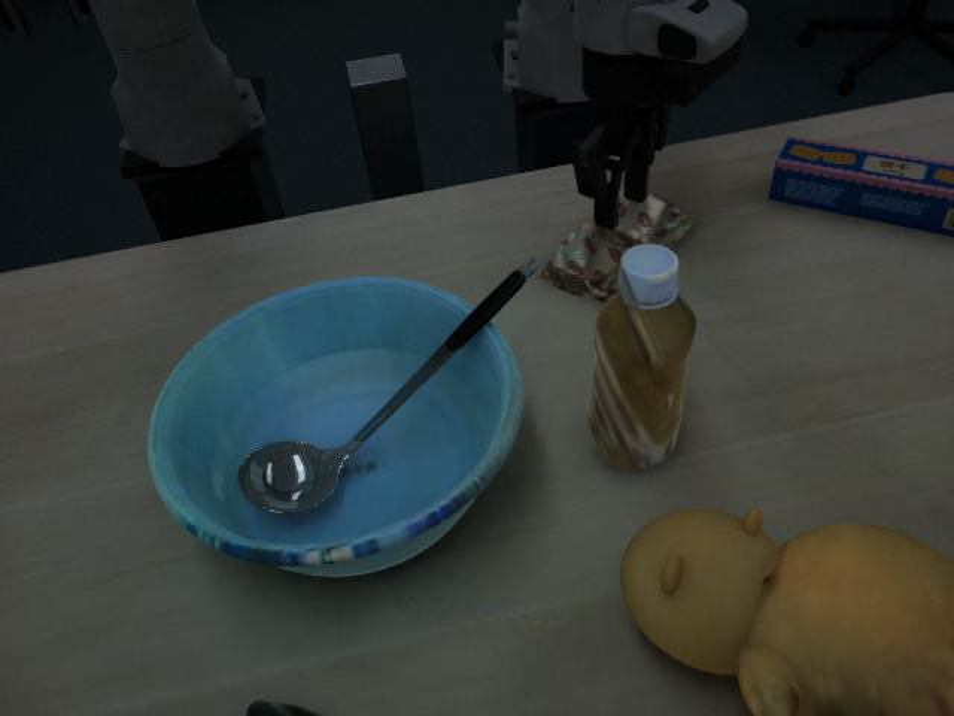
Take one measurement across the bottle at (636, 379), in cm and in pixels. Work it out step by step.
Physical span ~ 6.4 cm
Edges: (592, 376), (684, 383)
Apparent span = sqrt((684 - 592)**2 + (383 - 376)**2) = 92 px
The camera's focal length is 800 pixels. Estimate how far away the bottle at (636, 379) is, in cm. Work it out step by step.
Depth = focal length * physical span / apparent span = 800 * 6.4 / 92 = 55.7 cm
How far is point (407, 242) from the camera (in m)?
0.838
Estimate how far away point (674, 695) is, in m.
0.480
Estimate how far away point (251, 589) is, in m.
0.558
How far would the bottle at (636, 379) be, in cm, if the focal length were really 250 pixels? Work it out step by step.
Depth = focal length * physical span / apparent span = 250 * 6.4 / 92 = 17.4 cm
